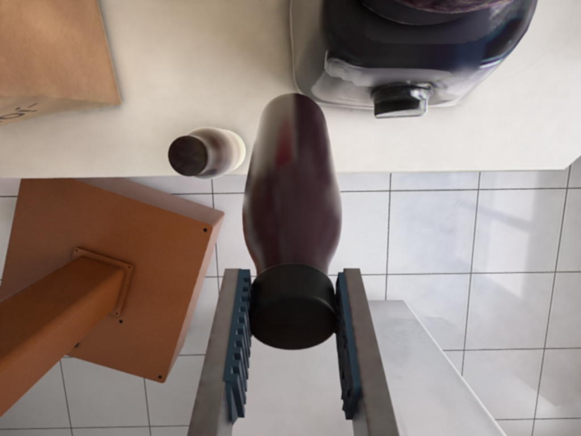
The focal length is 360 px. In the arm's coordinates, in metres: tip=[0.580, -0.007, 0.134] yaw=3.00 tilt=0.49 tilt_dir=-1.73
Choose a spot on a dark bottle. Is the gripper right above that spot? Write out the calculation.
Dark bottle: pixel (292, 174)
Where the gripper would land: (291, 244)
Error right in the picture ≈ 0.000 m
Error up in the picture ≈ 0.040 m
Picture right, in the arm's axes = (cos(yaw), sin(yaw)) = (cos(3.00), sin(3.00)) = (-0.990, 0.141)
Picture up, in the arm's axes = (-sin(yaw), cos(yaw)) = (-0.141, -0.990)
Move = error right × picture right + error up × picture up = 0.000 × (-0.990, 0.141) + 0.040 × (-0.141, -0.990) = (-0.006, -0.040) m
Goal = tip + move = (0.580, -0.007) + (-0.006, -0.040) = (0.574, -0.047) m
Length of the move = √((-0.006)² + (-0.040)²) = 0.040 m
Lined up (within 0.02 m)? 0.040 ≥ 0.02, so no
